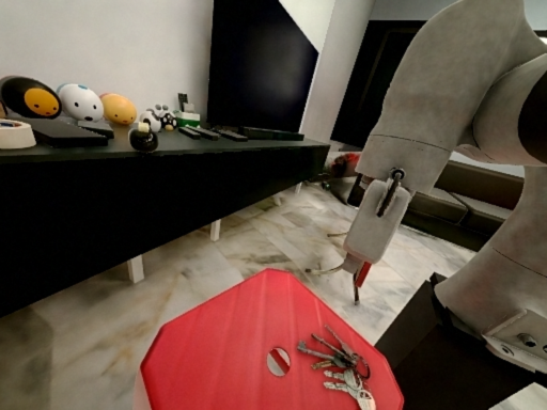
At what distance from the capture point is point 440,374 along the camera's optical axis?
377 millimetres

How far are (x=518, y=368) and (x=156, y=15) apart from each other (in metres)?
1.432

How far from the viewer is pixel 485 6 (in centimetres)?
15.6

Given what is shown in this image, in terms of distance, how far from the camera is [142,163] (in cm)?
52.2

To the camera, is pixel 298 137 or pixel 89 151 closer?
pixel 89 151

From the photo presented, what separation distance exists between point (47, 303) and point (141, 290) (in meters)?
0.269

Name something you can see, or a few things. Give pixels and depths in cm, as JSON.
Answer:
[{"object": "red plastic stool", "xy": [227, 328], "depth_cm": 27.6}, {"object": "keys", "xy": [330, 361], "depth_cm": 26.2}, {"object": "yellow egg-shaped ornament", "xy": [122, 106], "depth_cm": 67.7}, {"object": "black box", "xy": [58, 139], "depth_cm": 39.7}]

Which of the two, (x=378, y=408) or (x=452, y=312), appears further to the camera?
(x=452, y=312)

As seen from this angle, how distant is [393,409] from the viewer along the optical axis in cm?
23.4

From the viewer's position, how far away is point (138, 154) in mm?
503

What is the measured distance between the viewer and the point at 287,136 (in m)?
1.524

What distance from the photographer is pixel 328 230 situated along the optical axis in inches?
60.68

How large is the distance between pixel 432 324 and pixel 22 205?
83.8 cm

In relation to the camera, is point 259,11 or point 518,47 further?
point 259,11

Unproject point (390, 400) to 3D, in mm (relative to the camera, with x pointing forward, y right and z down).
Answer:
(241, 151, 252)

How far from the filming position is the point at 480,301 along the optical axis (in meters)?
0.330

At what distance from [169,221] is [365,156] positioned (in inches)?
26.47

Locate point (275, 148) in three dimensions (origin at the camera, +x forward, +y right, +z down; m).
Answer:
(1.110, 0.010, -0.333)
